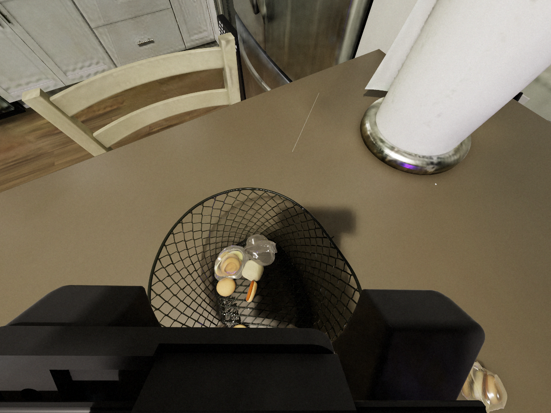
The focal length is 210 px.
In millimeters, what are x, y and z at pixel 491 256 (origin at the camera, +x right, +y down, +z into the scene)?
(294, 67, 305)

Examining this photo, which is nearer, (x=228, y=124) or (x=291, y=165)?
(x=291, y=165)

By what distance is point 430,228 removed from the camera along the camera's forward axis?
0.321m

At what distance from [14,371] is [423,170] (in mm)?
429

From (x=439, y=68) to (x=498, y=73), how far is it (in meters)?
0.052

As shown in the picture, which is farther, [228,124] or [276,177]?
[228,124]

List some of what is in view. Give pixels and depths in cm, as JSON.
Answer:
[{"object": "black wire basket", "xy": [300, 295], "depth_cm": 27.7}, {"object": "off-white rounded block", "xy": [254, 274], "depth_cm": 27.7}, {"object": "wooden chair", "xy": [107, 86], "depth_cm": 45.5}, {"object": "wrapped snack", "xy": [229, 270], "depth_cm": 26.5}, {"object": "silver paper towel holder", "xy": [373, 139], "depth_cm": 36.6}]

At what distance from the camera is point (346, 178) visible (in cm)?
35.6

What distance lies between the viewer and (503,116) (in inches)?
16.41

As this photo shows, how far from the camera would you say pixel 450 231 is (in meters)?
0.320

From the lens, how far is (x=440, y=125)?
0.290 meters

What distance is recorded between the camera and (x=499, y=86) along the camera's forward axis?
0.235 meters

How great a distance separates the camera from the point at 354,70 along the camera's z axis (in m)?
0.477

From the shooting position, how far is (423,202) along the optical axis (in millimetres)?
339

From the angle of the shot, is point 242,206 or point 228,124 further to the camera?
point 228,124

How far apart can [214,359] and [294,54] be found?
87.1cm

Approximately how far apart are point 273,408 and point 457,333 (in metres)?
0.038

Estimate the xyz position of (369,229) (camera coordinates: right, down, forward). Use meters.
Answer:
(0.137, 0.033, 0.320)
